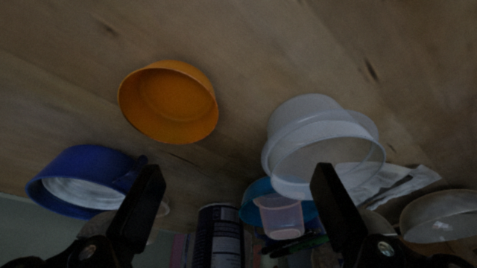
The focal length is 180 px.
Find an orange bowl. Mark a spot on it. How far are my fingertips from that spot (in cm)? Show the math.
Where the fingertips would meet: at (237, 157), depth ≈ 11.6 cm
Orange bowl: at (174, 100), depth ≈ 17.4 cm
Ahead = object depth - fingertip depth = 17.4 - 11.6 = 5.8 cm
Right of the fingertips ≈ -5.9 cm
Down from the fingertips ≈ -4.6 cm
Distance = sqrt(ahead^2 + right^2 + down^2) = sqrt(5.8^2 + (-5.9)^2 + (-4.6)^2) = 9.5 cm
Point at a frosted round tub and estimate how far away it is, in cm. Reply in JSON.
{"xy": [288, 165], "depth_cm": 19.9}
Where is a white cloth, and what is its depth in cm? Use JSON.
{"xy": [390, 174], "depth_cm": 25.0}
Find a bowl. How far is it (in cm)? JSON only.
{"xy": [433, 211], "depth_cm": 26.5}
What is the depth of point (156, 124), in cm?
17.7
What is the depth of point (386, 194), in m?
0.299
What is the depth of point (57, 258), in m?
0.064
